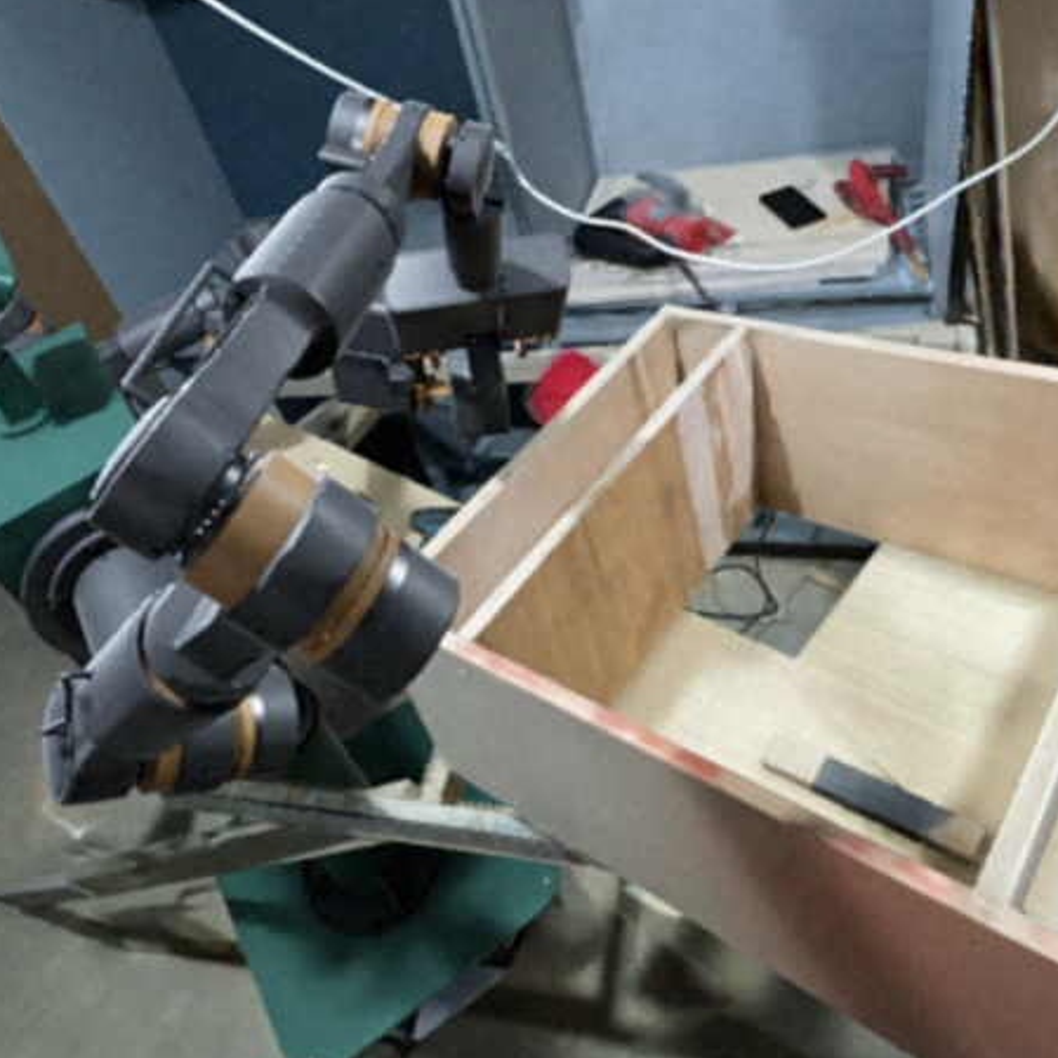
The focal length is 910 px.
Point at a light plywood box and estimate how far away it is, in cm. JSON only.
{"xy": [950, 488], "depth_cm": 100.2}
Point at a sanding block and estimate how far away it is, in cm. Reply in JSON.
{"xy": [797, 769], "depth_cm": 91.7}
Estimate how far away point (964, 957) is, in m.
0.57
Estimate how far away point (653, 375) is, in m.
1.11
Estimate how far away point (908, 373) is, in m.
0.94
